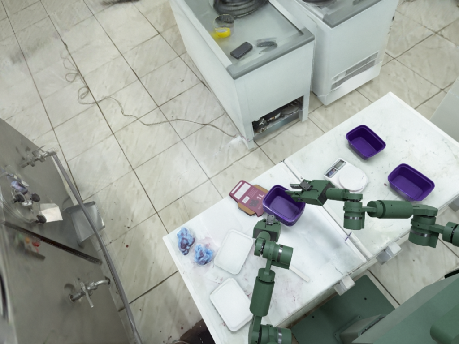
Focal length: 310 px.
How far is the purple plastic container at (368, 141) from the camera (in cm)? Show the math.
Actual span ≈ 16.4 cm
Edge pixels: (352, 129), (376, 153)
Apparent span = √((376 - 352)² + (153 - 129)²) = 34 px
Depth = focal length · actual span / apparent span = 310 · 16.4 / 34 = 149.5 cm
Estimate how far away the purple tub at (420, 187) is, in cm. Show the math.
Actual span ≈ 12.7 cm
Edge pixels: (401, 195), (418, 171)
Apparent span = √((418 - 401)² + (195 - 171)²) = 29 px
Depth = focal length · actual span / apparent span = 310 · 12.7 / 29 = 135.8 cm
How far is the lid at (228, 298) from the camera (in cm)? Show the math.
Actual span ≈ 18.1 cm
Edge pixels: (219, 285), (245, 323)
Apparent span = √((245 - 219)² + (323 - 285)²) = 46 px
Depth = focal length · actual span / apparent span = 310 · 18.1 / 46 = 122.0 cm
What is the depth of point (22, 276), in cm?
145.1
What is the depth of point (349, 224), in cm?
99.2
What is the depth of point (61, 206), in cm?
232.9
